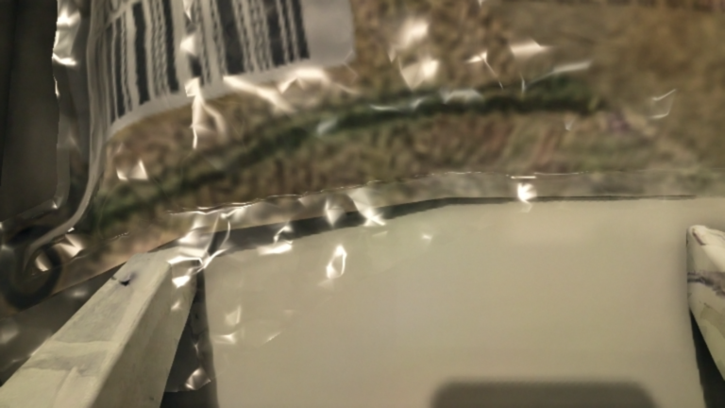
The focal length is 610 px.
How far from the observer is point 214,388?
0.12m

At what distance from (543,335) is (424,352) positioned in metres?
0.02

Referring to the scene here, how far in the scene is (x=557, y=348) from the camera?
11.9 centimetres

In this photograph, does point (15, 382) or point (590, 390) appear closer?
point (15, 382)

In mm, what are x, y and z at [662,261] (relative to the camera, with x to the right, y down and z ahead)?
(59, 11, 119)

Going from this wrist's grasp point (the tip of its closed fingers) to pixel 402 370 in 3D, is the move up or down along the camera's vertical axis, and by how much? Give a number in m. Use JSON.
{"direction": "down", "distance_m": 0.023}

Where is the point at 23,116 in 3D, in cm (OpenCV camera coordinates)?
(-7.6, -2.0, 13.6)

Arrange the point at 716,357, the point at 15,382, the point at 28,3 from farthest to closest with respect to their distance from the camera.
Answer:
the point at 28,3 > the point at 716,357 > the point at 15,382

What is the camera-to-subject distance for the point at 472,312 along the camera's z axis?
12.1 cm

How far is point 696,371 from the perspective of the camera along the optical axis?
0.381 feet

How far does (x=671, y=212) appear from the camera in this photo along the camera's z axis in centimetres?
12.0

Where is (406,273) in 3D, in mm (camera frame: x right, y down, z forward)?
(9, 14, 123)

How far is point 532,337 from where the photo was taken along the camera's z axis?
0.12 metres

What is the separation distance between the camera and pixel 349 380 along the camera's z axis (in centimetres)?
12.1

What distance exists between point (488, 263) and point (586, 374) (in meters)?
0.03

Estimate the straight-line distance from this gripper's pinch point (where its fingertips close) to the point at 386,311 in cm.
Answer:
1.5

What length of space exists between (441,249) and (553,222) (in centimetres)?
2.3

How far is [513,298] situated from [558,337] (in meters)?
0.01

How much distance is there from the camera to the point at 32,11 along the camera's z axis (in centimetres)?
13.9

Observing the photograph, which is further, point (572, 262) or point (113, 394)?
point (572, 262)

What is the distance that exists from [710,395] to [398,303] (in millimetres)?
61

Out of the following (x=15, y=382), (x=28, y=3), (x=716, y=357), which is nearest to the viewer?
(x=15, y=382)

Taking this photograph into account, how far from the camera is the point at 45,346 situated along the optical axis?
0.09 metres

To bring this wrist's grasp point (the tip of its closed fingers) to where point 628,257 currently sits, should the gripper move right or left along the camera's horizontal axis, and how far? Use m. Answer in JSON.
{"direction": "right", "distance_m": 0.038}

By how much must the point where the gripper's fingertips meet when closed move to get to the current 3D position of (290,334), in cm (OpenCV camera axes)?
(-3.0, 1.6, 0.2)

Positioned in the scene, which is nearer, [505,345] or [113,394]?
[113,394]
